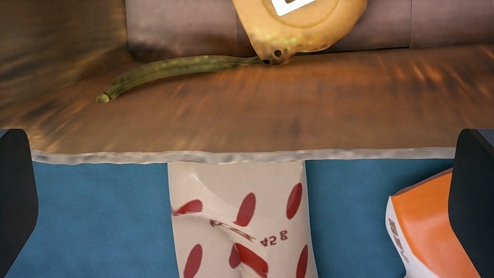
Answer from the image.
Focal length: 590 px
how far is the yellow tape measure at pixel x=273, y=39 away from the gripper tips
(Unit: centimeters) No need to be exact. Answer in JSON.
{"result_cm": 17}

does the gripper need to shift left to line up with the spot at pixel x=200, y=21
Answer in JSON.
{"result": true}

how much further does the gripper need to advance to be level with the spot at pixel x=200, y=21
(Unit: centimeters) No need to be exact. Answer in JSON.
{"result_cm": 21}

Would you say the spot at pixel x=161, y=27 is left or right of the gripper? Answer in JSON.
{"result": "left"}

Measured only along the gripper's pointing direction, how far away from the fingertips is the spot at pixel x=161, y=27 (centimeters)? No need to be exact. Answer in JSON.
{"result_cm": 21}

